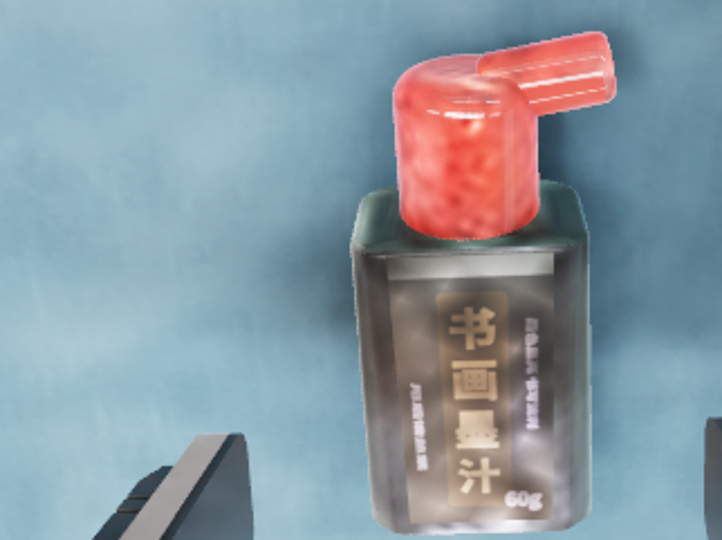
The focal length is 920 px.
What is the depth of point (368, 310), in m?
0.171
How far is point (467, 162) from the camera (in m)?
0.157
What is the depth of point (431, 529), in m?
0.194
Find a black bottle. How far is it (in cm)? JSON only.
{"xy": [498, 395], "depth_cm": 17.8}
